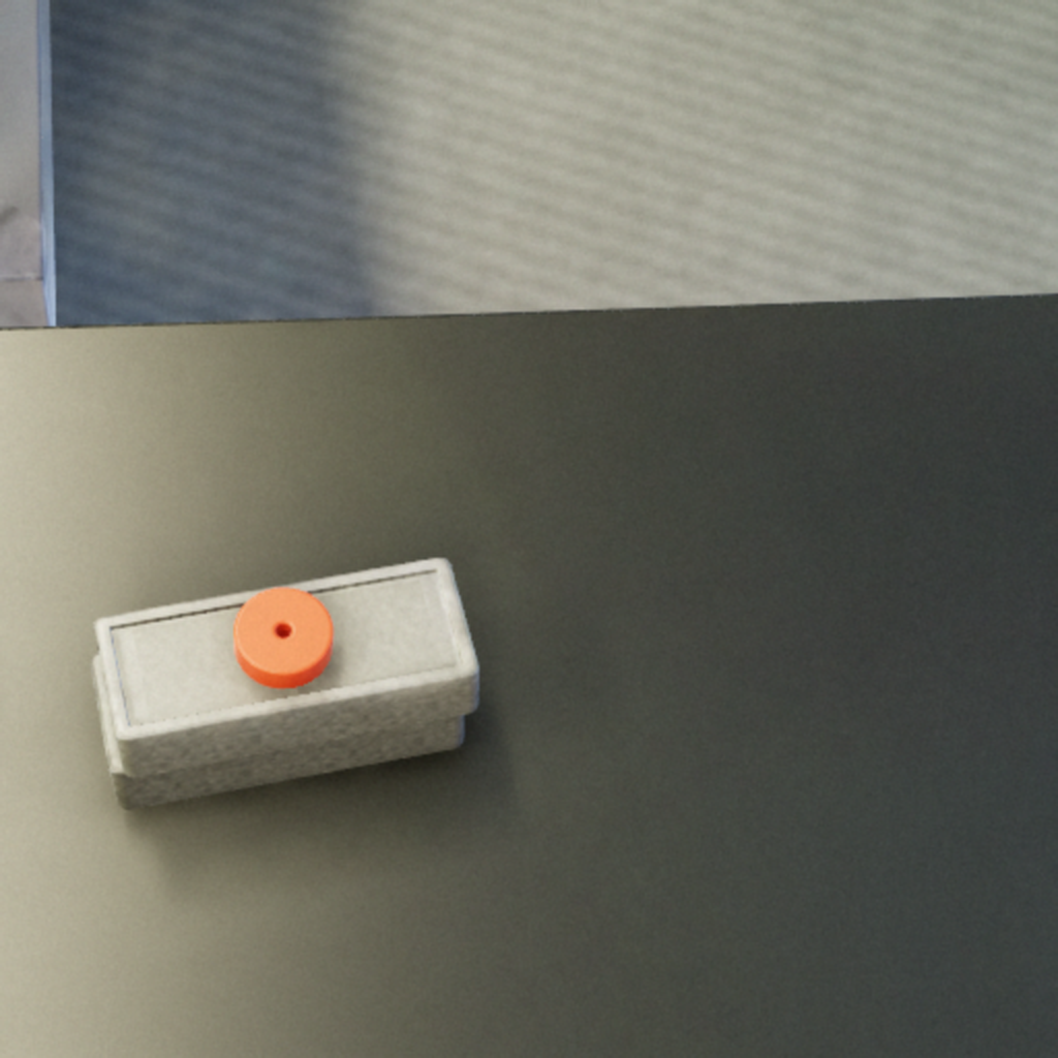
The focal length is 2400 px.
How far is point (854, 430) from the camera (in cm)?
96.0
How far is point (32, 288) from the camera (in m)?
1.570
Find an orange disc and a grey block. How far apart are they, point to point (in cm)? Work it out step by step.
Orange disc: pixel (269, 645), depth ≈ 81.1 cm
Grey block: pixel (416, 649), depth ≈ 83.0 cm
Gap across the image ≈ 4.9 cm
Depth gap = 83.0 - 81.1 = 1.9 cm
Straight-line distance = √(gap across the image² + depth gap²) = √(4.9² + 1.9²) = 5.3 cm
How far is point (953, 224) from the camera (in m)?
1.955
